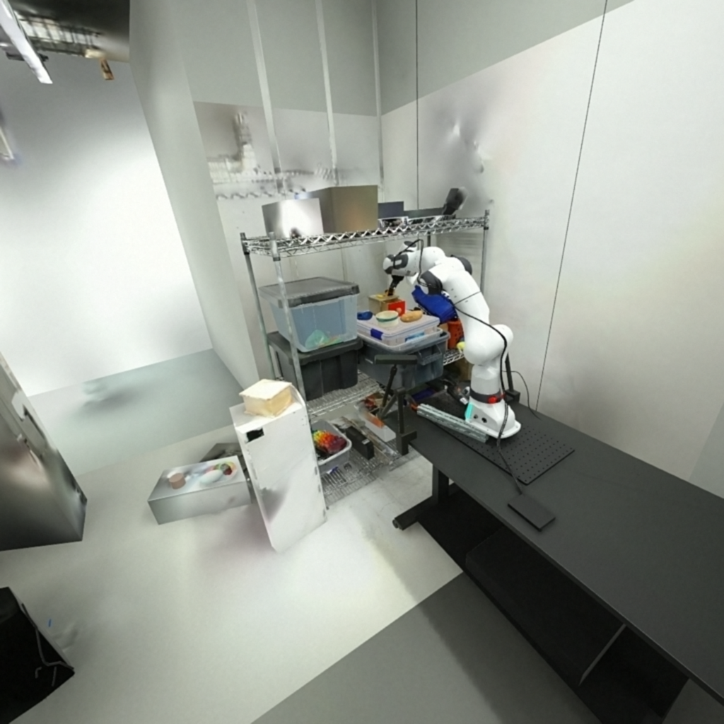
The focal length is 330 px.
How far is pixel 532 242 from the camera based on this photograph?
72.66 inches

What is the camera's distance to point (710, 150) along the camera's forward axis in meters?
1.21

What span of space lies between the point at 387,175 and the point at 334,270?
34.15 inches

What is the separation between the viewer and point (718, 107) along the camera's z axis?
1.17 m

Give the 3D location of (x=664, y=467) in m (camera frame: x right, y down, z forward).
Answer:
(1.522, 0.531, 1.633)

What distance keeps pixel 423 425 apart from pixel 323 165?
2.05 metres

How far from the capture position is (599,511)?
1.00 meters

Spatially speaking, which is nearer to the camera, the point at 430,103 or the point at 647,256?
the point at 647,256

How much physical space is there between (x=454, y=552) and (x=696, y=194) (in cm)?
181.8

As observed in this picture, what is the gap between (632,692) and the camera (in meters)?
1.09

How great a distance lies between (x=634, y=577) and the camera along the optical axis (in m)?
0.82

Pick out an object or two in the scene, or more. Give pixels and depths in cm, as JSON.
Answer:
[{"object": "clear storage lid", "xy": [419, 324], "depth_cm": 178.7}, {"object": "large translucent bin", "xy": [338, 314], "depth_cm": 168.9}, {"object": "cream box", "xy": [274, 396], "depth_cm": 147.2}, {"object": "black lid", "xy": [309, 291], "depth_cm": 163.1}]

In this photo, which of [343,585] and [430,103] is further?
[430,103]

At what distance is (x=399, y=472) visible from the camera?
7.195ft

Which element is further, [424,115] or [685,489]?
[424,115]

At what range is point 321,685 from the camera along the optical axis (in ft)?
4.04

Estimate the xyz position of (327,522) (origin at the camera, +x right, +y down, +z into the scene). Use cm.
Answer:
(-20.2, 92.9, 187.8)

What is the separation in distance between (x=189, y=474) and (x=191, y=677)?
1028 mm
